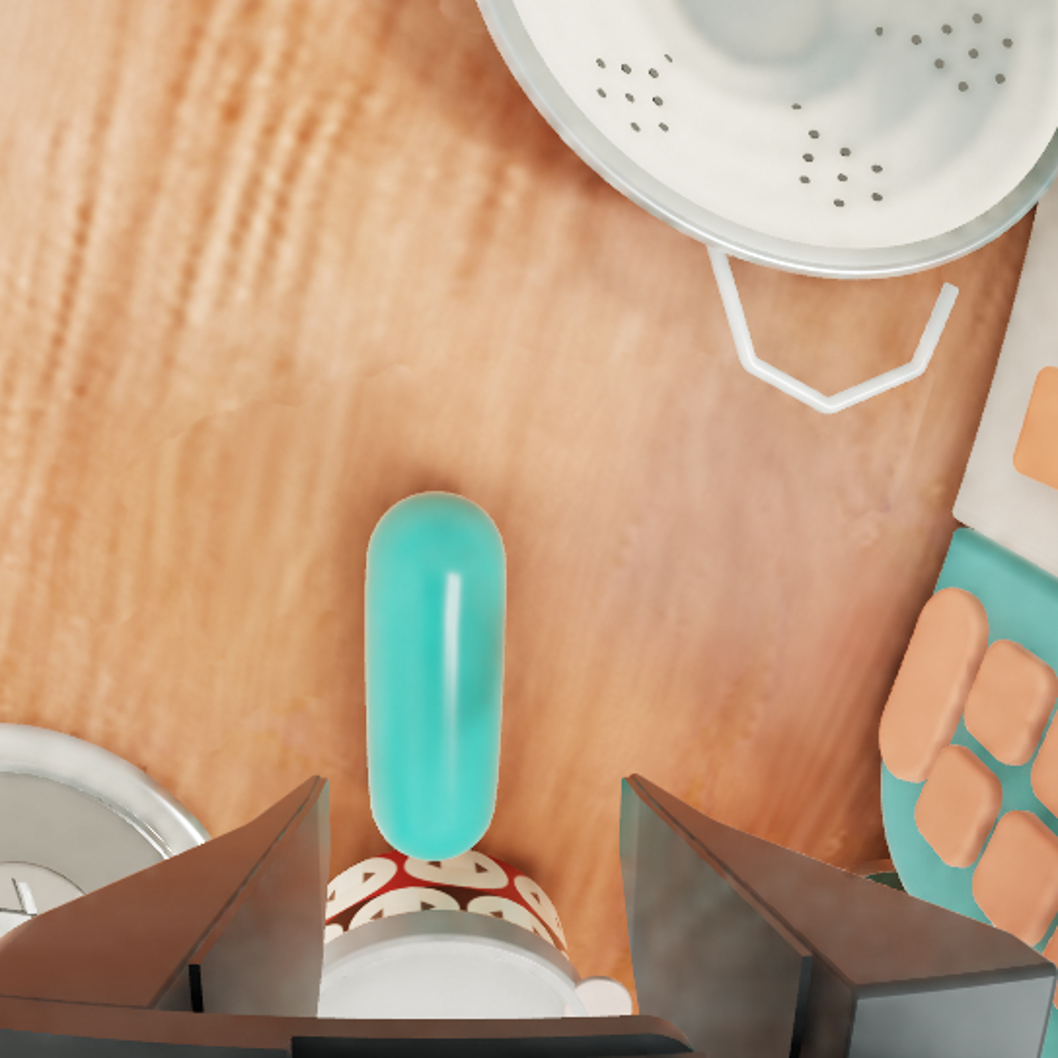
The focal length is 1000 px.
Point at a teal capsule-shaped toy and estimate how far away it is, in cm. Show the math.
Location: (431, 811)
Endpoints: (435, 491), (435, 861)
Apparent span = 861 - 491 = 370 px
Physical span ≈ 6.9 cm
Distance = focal length · physical span / apparent span = 1000 · 6.9 / 370 = 18.6 cm
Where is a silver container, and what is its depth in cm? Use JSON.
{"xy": [858, 160], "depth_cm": 14.0}
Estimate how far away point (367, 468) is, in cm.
18.2
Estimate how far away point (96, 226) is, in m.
0.161
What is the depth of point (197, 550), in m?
0.186
